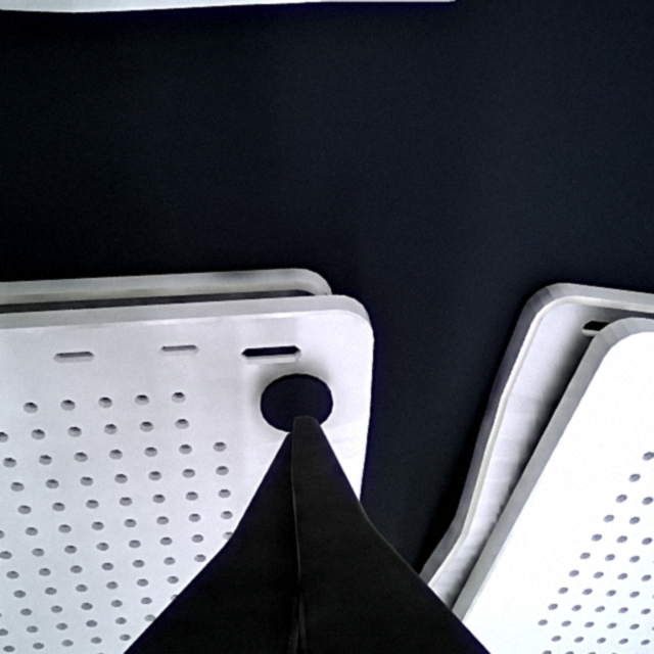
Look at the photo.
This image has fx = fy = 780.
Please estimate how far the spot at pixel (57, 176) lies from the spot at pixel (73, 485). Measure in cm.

5.3

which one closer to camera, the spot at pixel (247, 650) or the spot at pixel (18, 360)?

spot at pixel (247, 650)

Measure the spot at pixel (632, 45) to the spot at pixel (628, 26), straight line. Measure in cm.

0.3

